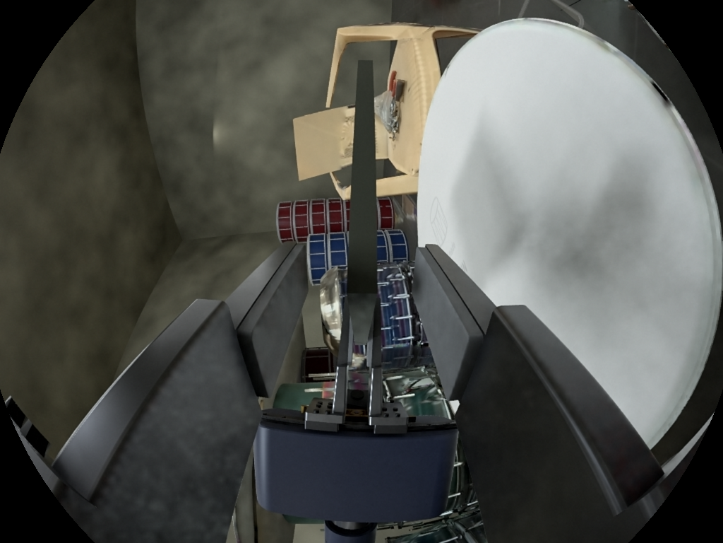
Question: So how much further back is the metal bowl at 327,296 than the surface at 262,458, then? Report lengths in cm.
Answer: 83.6 cm

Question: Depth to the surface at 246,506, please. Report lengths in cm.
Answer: 32.3 cm

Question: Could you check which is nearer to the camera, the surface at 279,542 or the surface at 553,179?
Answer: The surface at 553,179

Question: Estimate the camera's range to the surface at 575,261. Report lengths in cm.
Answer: 13.7 cm

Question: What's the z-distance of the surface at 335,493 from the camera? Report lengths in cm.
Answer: 14.2 cm

